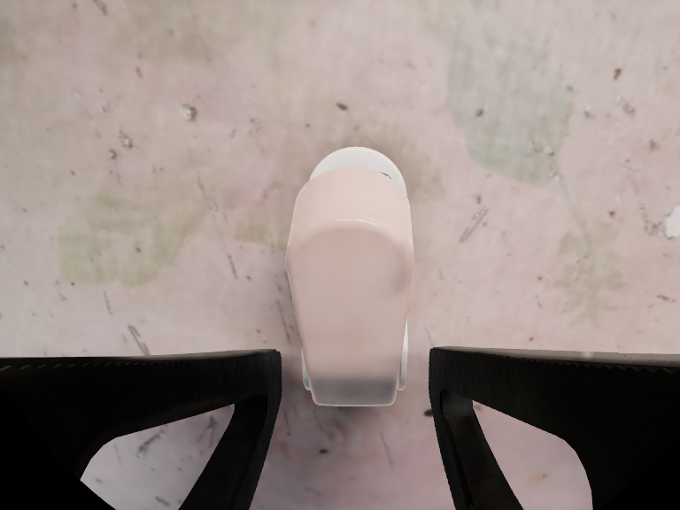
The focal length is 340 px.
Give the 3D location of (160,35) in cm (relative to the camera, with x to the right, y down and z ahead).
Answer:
(-4.5, -5.6, 9.1)

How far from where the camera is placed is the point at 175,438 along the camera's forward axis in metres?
0.13

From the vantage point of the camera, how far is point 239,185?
0.10 meters

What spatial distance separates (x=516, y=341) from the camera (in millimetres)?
108

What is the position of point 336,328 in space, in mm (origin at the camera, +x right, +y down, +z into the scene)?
(0, 13, 60)

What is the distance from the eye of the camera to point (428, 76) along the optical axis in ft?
0.29

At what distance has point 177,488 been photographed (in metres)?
0.14

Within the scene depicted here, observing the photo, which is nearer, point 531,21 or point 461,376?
point 461,376

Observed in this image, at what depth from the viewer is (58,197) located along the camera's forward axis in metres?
0.10

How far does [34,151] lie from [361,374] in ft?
0.36

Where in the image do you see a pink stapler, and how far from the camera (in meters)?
(340, 287), 0.054 meters

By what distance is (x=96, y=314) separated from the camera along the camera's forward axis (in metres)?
0.12

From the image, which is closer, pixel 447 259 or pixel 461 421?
pixel 461 421

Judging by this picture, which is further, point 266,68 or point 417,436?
point 417,436

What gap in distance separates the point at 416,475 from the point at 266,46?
0.495 ft

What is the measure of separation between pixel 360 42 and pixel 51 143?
9.0cm

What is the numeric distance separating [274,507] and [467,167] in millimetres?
145

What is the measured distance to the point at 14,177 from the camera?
10.4 centimetres
